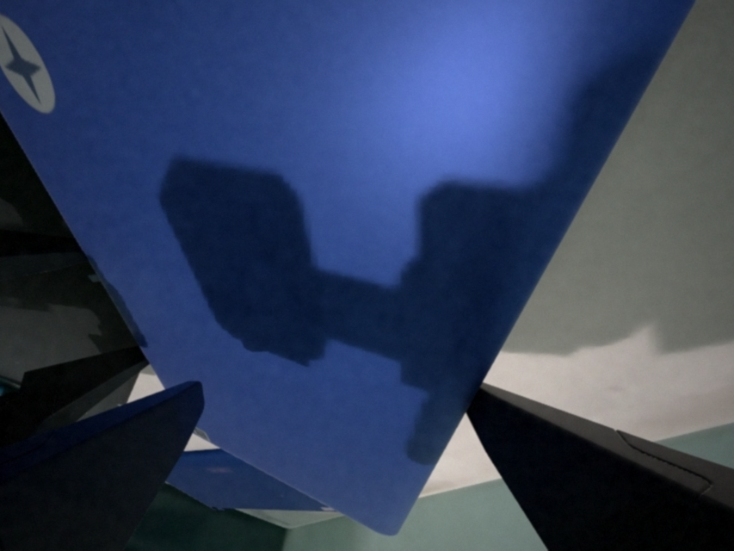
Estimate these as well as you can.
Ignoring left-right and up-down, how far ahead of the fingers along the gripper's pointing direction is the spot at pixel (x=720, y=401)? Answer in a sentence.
I'd say 4.8 cm.
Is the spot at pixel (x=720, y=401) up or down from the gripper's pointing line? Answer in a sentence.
It's down.
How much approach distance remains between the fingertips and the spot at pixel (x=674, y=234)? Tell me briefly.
Around 2.7 cm to go.
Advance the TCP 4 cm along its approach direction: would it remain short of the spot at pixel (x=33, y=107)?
No
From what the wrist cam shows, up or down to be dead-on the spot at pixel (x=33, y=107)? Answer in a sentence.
Shift up.
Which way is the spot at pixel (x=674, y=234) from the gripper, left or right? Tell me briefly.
Right for the spot at pixel (x=674, y=234).
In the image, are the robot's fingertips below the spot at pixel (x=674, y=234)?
Yes.
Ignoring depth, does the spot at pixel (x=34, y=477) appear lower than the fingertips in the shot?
Yes.
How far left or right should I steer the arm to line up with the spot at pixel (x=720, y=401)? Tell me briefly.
Just about 20.8 cm to the right.
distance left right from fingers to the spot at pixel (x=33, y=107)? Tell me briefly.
Estimate: 9.0 cm to the left.
